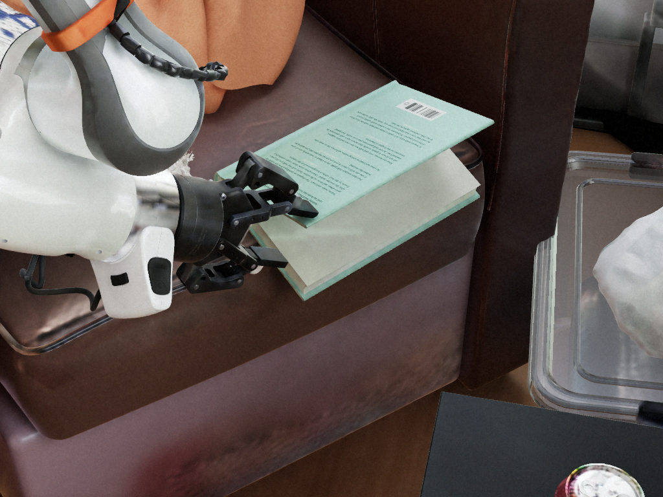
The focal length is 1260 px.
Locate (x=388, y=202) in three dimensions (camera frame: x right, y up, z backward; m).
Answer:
(0.059, 0.047, -1.292)

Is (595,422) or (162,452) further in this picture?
(162,452)

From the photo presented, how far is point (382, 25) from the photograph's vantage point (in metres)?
1.488

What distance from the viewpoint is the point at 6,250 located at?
48.97 inches

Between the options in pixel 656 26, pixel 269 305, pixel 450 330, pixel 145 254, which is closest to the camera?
pixel 145 254

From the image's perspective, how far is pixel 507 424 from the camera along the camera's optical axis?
1097 mm

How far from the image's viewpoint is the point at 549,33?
4.363 feet

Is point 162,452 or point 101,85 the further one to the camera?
point 162,452

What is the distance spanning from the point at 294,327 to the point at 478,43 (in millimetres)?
363

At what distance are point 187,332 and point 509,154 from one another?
414 millimetres

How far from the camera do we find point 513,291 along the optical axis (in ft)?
5.135

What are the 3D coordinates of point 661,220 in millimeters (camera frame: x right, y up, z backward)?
(372, 32, -1420)

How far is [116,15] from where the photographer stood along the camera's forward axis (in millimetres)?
852

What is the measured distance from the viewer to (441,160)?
4.363ft

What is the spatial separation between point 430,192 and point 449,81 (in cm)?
17.7

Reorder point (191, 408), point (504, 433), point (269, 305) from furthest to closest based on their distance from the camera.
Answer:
point (191, 408), point (269, 305), point (504, 433)

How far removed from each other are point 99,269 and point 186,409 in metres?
0.385

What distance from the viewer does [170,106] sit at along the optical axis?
0.887 m

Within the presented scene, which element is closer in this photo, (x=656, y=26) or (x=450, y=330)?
(x=450, y=330)

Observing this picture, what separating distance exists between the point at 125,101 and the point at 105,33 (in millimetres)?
48

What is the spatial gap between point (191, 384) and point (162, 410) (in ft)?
0.206

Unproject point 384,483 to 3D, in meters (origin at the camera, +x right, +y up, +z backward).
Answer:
(0.069, -0.304, -1.625)

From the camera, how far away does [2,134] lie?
925 millimetres
